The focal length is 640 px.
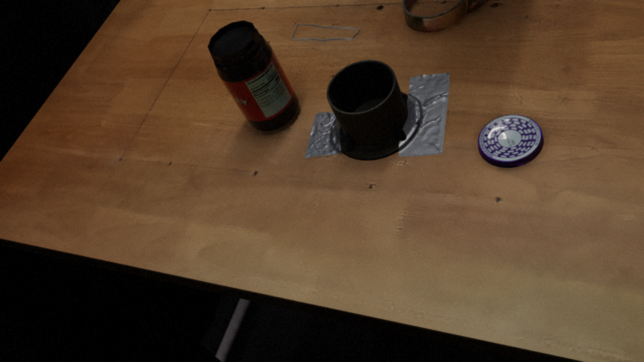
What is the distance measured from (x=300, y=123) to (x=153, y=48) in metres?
0.353

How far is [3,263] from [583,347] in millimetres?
871

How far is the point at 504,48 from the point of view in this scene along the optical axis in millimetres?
764

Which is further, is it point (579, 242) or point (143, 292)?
point (143, 292)

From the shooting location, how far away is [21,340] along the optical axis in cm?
108.5

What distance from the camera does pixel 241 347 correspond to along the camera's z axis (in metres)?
1.648

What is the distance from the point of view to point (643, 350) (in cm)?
51.4

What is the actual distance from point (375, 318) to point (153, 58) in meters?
0.597

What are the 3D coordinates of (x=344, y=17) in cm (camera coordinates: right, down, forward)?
(3.2, -23.1, 90.4)

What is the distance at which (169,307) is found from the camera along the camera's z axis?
1.377 metres

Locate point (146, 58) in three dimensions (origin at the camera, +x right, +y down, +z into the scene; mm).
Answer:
(-277, -193, 1010)

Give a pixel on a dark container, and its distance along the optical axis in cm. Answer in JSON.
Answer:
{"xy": [248, 58], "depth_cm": 72.6}

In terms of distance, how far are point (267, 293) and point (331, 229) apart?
96mm

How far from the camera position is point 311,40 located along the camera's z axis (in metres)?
0.897

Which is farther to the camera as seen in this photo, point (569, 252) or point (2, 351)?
point (2, 351)

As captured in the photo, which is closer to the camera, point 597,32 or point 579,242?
point 579,242

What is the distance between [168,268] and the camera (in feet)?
2.405

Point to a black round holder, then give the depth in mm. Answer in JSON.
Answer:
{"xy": [363, 107], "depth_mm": 780}

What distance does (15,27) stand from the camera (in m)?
1.004
